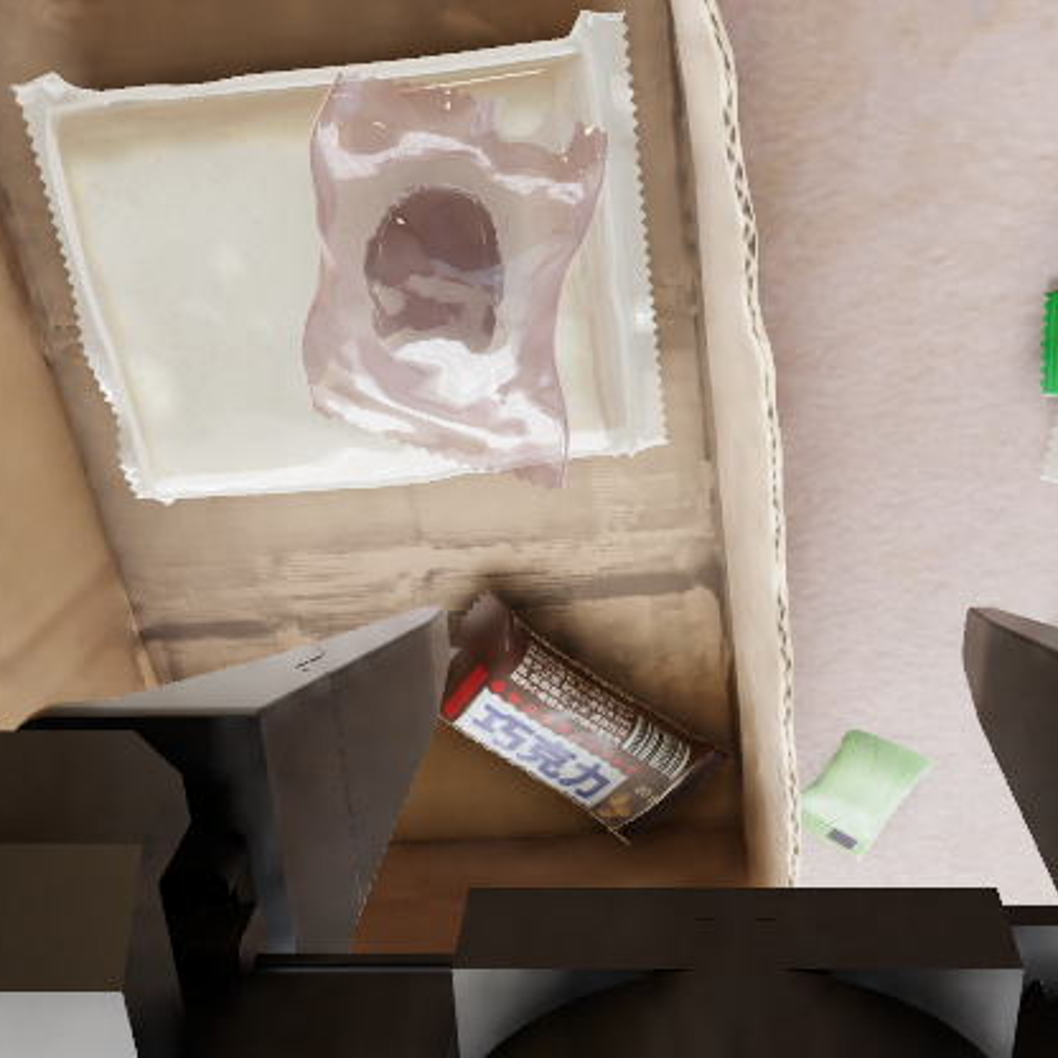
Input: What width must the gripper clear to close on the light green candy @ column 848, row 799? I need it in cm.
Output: about 2.4 cm
